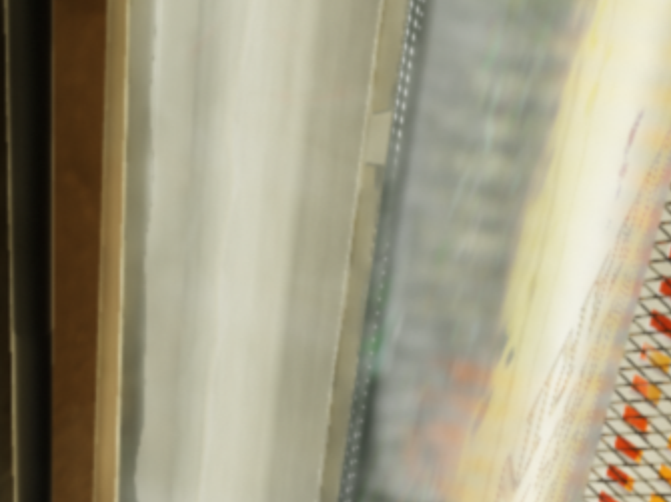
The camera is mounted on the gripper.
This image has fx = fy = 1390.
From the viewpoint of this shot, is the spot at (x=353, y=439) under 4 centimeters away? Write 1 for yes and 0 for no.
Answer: 0
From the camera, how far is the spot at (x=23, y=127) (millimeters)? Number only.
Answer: 109
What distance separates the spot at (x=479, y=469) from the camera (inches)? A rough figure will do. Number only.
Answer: 4
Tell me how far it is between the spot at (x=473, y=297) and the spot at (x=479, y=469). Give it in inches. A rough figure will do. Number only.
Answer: 1
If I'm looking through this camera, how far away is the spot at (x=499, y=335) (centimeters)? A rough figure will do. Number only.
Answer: 10
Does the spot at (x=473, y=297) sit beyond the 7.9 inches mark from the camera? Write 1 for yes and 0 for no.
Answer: 0
